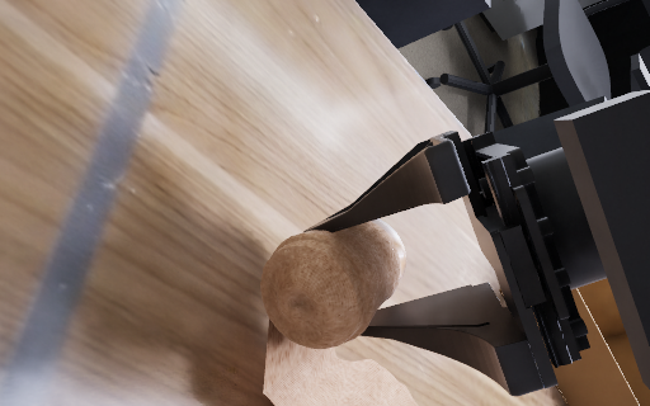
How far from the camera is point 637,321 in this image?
213 millimetres

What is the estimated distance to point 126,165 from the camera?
0.340m

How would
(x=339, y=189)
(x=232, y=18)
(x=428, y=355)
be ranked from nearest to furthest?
(x=232, y=18) < (x=339, y=189) < (x=428, y=355)

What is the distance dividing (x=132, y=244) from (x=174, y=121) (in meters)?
0.074

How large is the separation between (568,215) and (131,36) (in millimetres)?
225

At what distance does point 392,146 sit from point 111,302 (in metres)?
0.283

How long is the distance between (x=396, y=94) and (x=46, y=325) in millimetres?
352

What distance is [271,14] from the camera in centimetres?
46.2

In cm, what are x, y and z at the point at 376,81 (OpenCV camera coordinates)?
(3.9, -9.1, 54.8)

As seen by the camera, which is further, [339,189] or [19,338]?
[339,189]

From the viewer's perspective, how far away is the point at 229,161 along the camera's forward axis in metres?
0.396

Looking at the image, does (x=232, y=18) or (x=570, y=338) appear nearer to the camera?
(x=570, y=338)

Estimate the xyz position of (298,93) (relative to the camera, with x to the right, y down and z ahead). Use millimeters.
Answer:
(-17, -70, 465)

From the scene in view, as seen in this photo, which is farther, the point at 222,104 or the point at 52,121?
the point at 222,104

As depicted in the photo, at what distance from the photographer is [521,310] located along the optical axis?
0.850 ft

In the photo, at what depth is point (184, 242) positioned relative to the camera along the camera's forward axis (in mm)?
356

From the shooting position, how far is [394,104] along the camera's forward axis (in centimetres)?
56.1

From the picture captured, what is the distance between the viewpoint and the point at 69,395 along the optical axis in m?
0.288

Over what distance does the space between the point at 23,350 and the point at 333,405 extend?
0.179 meters

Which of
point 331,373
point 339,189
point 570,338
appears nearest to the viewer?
point 570,338

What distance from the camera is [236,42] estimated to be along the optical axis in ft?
1.403

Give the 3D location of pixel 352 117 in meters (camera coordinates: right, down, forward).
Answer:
(0.019, -0.060, 0.508)

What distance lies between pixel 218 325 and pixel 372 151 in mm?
204
